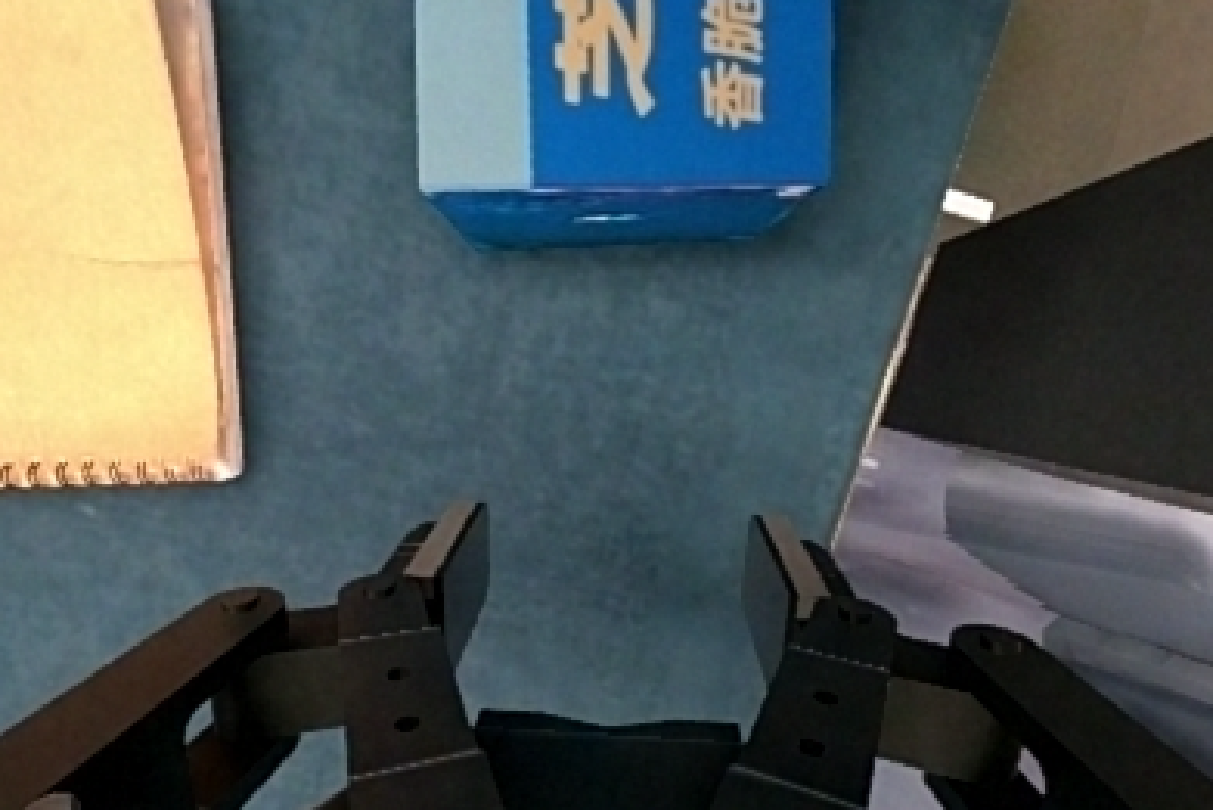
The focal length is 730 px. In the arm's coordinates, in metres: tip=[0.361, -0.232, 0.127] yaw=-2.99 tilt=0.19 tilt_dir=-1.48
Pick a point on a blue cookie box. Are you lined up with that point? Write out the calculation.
Blue cookie box: pixel (690, 1)
Where the gripper would land: (616, 495)
Error right in the picture: about 0.012 m
Error up in the picture: about 0.122 m
Picture right, in the arm's axes = (cos(yaw), sin(yaw)) = (cos(-2.99), sin(-2.99)) = (-0.989, -0.151)
Picture up, in the arm's axes = (-sin(yaw), cos(yaw)) = (0.151, -0.989)
Move = error right * picture right + error up * picture up = 0.012 * (-0.989, -0.151) + 0.122 * (0.151, -0.989) = (0.007, -0.122) m
Target = tip + move = (0.361, -0.232) + (0.007, -0.122) = (0.368, -0.354) m
Distance to move = sqrt(0.007^2 + (-0.122)^2) = 0.122 m
Lined up (within 0.02 m)? 0.122 >= 0.02, so no
